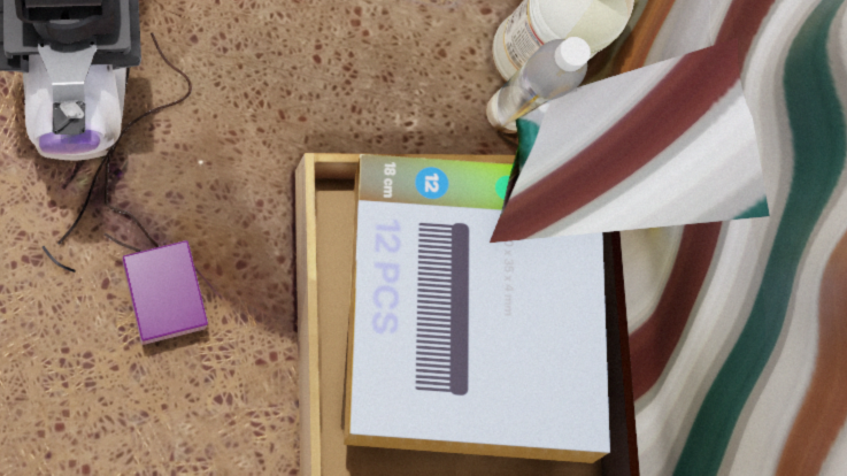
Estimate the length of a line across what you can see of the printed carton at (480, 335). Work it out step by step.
True size: about 25.6 cm
Endpoints: (476, 454), (488, 162)
Size in the image = sqrt((488 - 476)^2 + (454 - 162)^2) = 292 px
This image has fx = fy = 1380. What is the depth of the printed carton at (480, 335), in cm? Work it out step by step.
Distance from the camera = focal length * true size / size in the image = 1380 * 25.6 / 292 = 121.0 cm
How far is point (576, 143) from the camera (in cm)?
118.3
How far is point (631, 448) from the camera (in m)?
1.22
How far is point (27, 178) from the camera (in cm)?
132.9
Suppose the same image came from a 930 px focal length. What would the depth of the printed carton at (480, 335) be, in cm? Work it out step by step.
Distance from the camera = focal length * true size / size in the image = 930 * 25.6 / 292 = 81.5 cm
